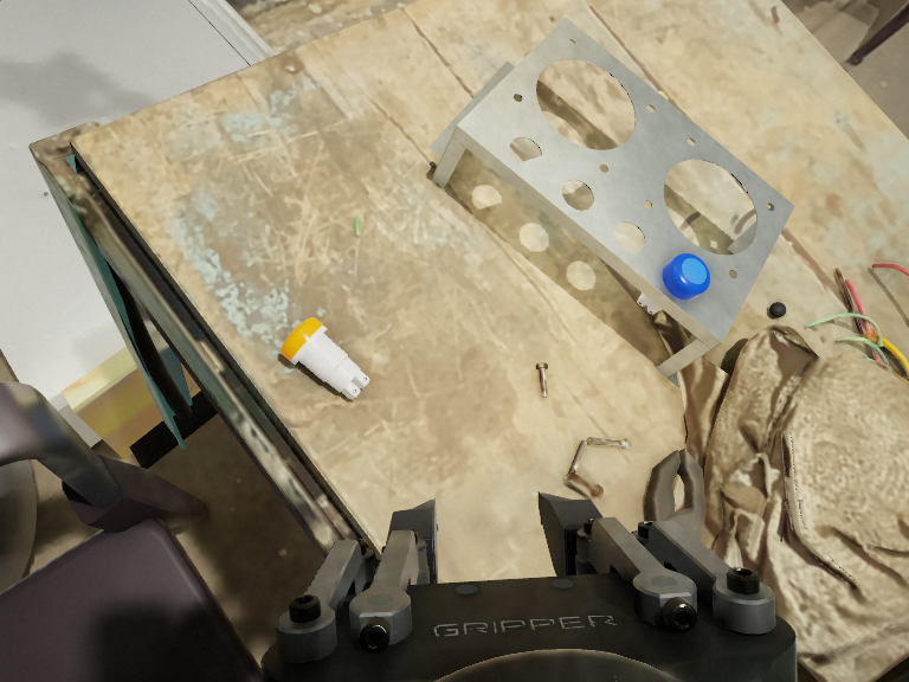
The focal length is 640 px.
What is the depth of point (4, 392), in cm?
37.1
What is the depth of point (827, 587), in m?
0.36
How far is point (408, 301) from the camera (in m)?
0.40
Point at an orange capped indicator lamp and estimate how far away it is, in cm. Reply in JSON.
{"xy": [323, 362], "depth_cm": 34.8}
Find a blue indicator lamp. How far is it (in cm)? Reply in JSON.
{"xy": [688, 280], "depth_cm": 37.4}
